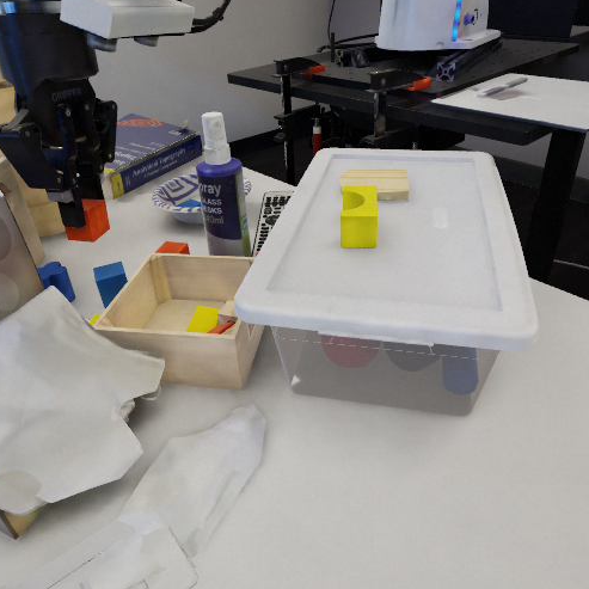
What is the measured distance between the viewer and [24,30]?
35.2 centimetres

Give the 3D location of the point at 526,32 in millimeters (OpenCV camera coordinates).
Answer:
(468, -529, 974)

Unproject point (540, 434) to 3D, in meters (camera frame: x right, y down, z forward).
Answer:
(0.191, 0.108, 0.388)

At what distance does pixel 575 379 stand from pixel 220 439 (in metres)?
0.308

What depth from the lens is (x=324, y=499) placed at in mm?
354

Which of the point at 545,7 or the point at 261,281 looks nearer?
the point at 261,281

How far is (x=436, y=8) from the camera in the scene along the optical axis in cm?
72.0

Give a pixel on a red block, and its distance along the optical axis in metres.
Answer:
(92, 227), 0.453 metres

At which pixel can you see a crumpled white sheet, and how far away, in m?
[178, 491], 0.360 m

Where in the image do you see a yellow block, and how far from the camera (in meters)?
[355,235], 0.397 meters

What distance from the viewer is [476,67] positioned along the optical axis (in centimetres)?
77.5

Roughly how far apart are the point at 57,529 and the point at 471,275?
13.53 inches

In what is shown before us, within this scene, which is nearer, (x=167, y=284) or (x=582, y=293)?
(x=167, y=284)

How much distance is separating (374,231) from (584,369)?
23.2 cm

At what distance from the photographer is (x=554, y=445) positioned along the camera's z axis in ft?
1.245

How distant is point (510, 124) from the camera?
1.855 feet

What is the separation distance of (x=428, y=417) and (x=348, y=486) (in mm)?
93

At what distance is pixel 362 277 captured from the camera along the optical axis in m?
0.369

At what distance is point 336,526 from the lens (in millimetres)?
338

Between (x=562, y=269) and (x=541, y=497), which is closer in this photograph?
(x=541, y=497)
